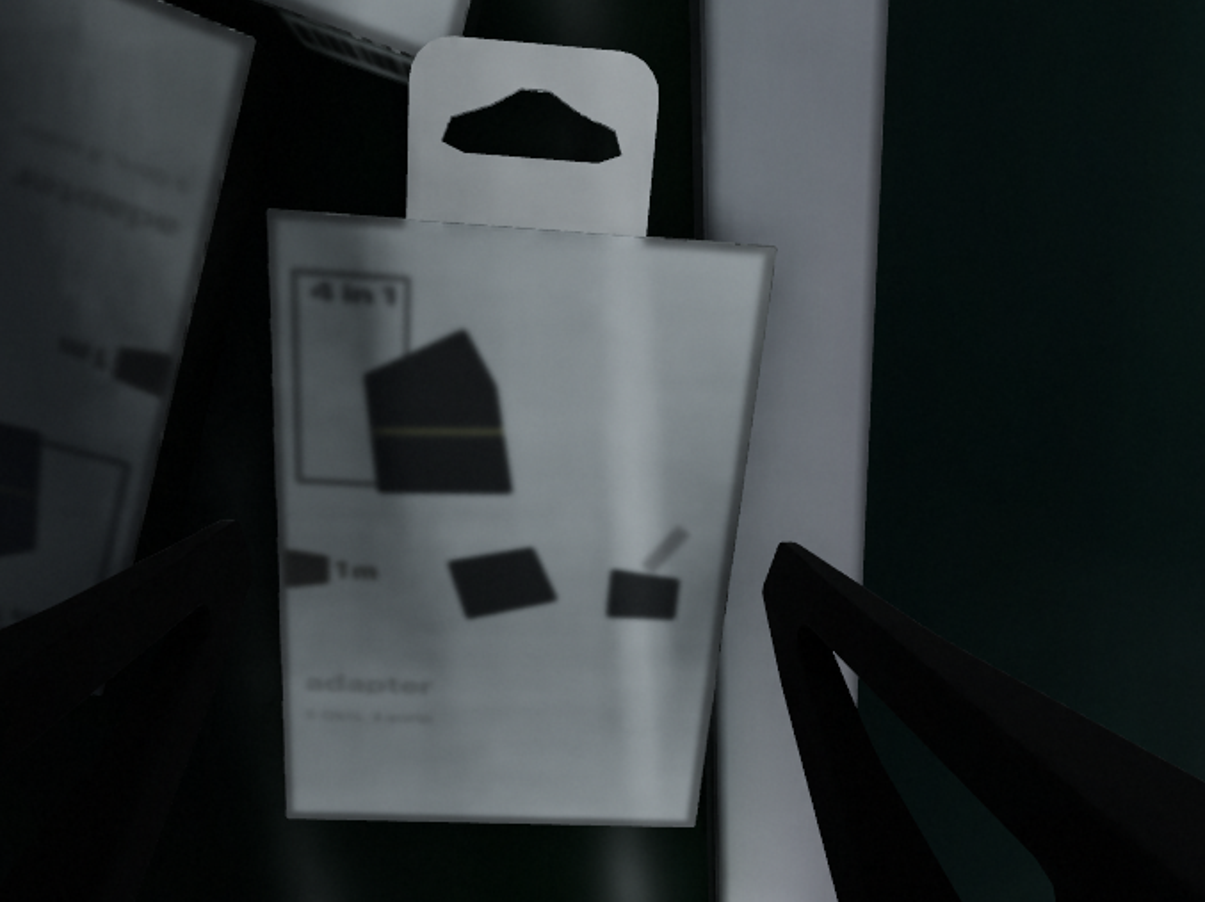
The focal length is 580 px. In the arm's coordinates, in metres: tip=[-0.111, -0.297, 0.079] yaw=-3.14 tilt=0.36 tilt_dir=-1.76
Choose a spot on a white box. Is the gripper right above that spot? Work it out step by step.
White box: pixel (522, 440)
Spot straight below the gripper: (511, 534)
Error right in the picture: about 0.002 m
Error up in the picture: about 0.021 m
Picture right, in the arm's axes = (cos(yaw), sin(yaw)) = (cos(-3.14), sin(-3.14)) = (-1.000, -0.002)
Picture up, in the arm's axes = (-sin(yaw), cos(yaw)) = (0.002, -1.000)
Move = error right * picture right + error up * picture up = 0.002 * (-1.000, -0.002) + 0.021 * (0.002, -1.000) = (-0.002, -0.021) m
Target = tip + move = (-0.111, -0.297) + (-0.002, -0.021) = (-0.113, -0.318) m
Distance to move = sqrt((-0.002)^2 + (-0.021)^2) = 0.021 m
Lined up (within 0.02 m)? 0.021 >= 0.02, so no
